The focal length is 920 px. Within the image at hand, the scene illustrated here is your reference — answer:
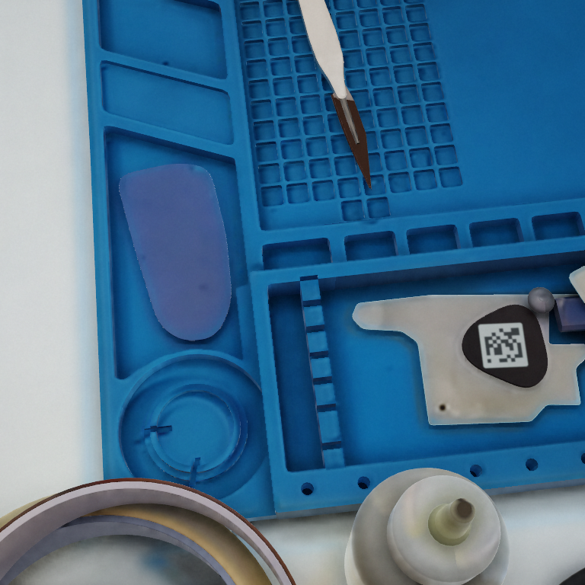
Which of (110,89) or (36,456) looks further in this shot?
(110,89)

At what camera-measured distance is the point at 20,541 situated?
215 mm

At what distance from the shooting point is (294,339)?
0.891ft

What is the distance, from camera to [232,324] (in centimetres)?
27.3

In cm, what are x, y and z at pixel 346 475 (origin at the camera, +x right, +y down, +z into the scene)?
(1.4, 4.9, 24.6)

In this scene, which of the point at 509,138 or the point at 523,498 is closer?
the point at 523,498

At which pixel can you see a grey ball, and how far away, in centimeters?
(542, 305), 26.8 centimeters

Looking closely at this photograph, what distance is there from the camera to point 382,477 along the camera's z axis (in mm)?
246

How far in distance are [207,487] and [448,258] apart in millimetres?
95

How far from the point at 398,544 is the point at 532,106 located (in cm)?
17.7

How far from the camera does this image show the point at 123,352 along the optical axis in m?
0.27

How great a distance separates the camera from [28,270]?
0.930 feet

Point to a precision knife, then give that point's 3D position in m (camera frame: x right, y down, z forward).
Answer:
[349, 116], at (0.018, -0.057, 0.298)

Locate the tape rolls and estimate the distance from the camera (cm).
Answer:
(123, 492), 21.2 cm

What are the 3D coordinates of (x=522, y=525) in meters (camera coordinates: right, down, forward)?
(0.063, 0.064, 0.254)

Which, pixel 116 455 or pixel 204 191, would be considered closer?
pixel 116 455

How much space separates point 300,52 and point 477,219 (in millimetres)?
84

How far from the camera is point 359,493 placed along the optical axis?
9.63 inches

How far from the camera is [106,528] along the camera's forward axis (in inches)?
9.27
